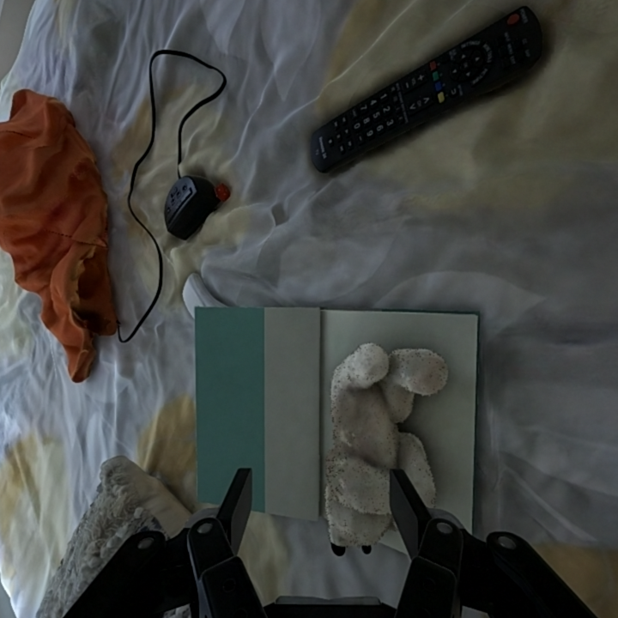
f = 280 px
Judging from the image, how far is the black controller @ <182, 206> from the orange blanket @ <51, 165>? Roughly is fine.
Answer:
12 in
How far from the camera would you say the black controller @ <182, 206> is? Roughly is fine.
Answer:
16 in
How far is the spot at <332, 263> located from the black tv remote control @ <463, 62>? Roughly is fine.
Answer:
8 in
